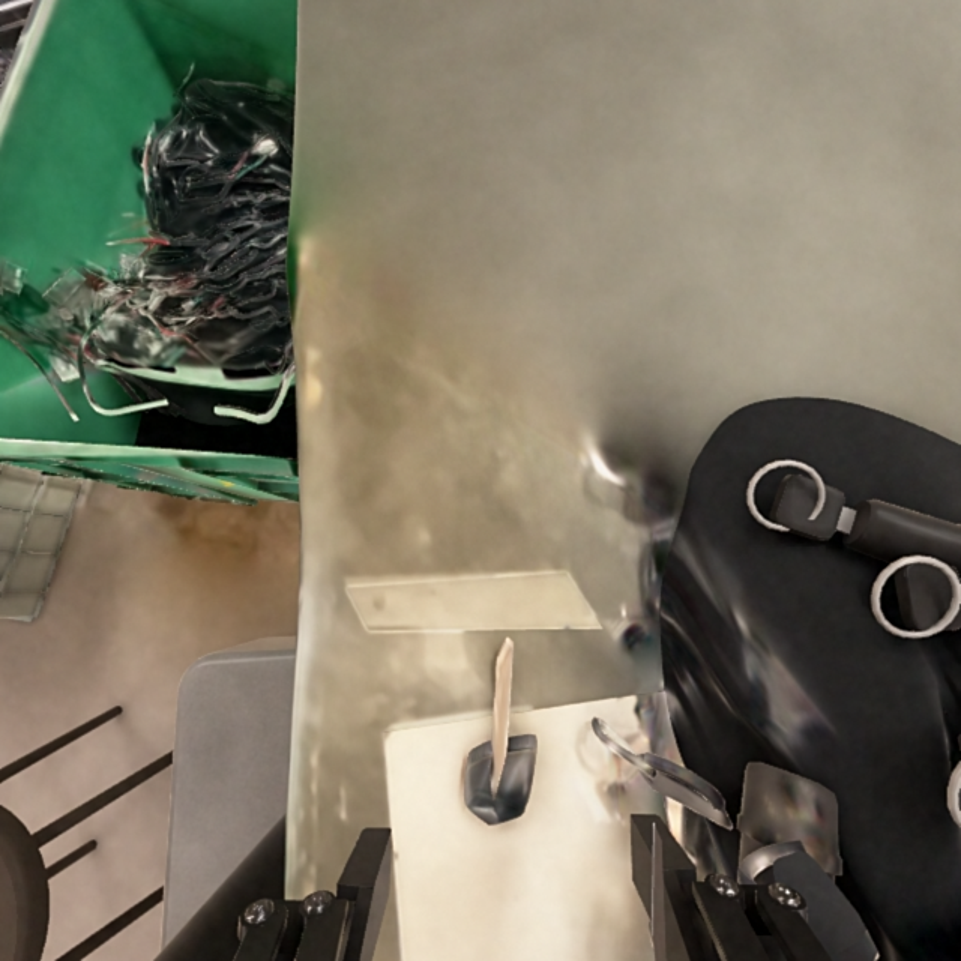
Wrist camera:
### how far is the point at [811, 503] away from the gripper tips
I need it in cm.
14.0 centimeters

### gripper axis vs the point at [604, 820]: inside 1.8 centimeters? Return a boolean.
false

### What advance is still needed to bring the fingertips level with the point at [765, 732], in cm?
2.3 centimeters

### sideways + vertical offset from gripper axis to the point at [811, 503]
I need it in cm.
10.3 centimeters to the right, 9.0 centimeters up

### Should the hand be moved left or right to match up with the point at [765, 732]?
right

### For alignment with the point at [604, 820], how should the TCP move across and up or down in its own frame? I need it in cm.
3.6 centimeters to the right, 2.0 centimeters down

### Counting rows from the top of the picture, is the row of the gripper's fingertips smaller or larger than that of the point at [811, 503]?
larger

